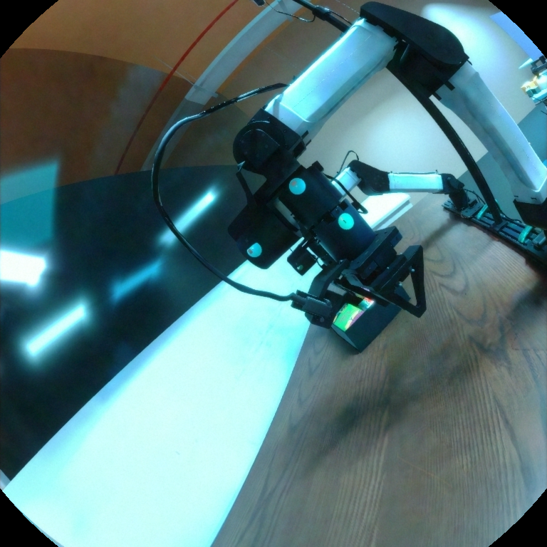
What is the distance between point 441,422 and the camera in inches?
9.49

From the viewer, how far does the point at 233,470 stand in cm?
44.7

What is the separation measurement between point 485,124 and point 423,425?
41.9cm

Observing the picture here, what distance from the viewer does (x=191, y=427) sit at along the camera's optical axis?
0.462 meters

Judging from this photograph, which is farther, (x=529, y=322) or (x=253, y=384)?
(x=253, y=384)

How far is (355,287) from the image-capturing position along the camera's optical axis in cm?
30.7

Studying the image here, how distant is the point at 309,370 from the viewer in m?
0.681

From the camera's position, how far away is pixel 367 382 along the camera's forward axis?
0.451m

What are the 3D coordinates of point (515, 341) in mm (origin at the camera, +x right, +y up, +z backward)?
(370, -104, -222)

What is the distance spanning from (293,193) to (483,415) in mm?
379

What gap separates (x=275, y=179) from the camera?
232 millimetres

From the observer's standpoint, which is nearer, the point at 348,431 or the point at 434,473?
the point at 434,473

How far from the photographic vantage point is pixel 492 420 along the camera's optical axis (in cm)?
17.3

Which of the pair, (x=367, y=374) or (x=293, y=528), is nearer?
(x=293, y=528)

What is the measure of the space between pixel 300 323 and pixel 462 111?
3.083 ft

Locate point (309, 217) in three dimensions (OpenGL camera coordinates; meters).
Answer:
(0.037, 0.058, -0.243)

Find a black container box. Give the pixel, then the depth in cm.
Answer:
[375, 315], 55.9 cm

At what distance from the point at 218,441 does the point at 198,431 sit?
0.191ft
